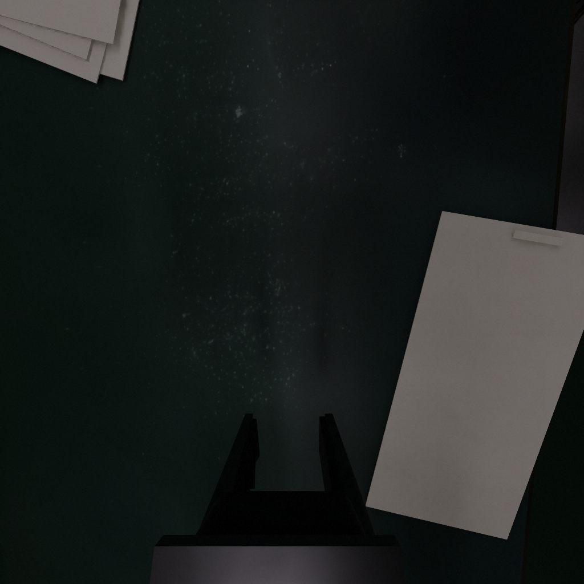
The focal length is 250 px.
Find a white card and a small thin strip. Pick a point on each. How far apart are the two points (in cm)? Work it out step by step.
White card: pixel (507, 307), depth ≈ 15.6 cm
Small thin strip: pixel (549, 240), depth ≈ 14.7 cm
Offset across the image ≈ 4.3 cm
Depth offset = 15.6 - 14.7 = 0.9 cm
Total distance = sqrt(offset across the image^2 + depth offset^2) = sqrt(4.3^2 + 0.9^2) = 4.4 cm
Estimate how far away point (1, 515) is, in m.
0.21
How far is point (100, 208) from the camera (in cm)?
17.1
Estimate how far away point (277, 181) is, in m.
0.16
